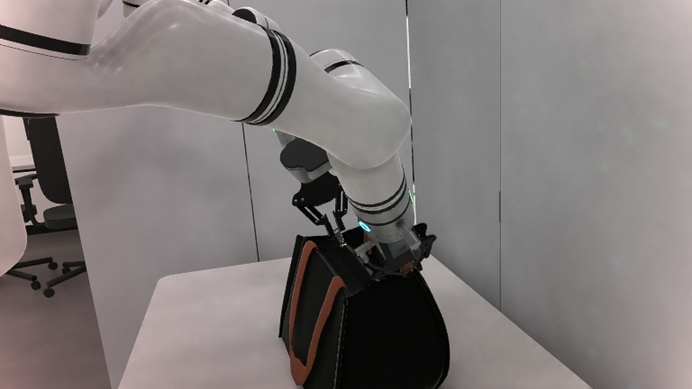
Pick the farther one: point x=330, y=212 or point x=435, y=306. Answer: point x=330, y=212
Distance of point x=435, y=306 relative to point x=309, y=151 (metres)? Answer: 0.244
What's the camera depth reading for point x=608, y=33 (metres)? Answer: 0.571
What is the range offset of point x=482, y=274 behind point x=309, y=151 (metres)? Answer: 0.433
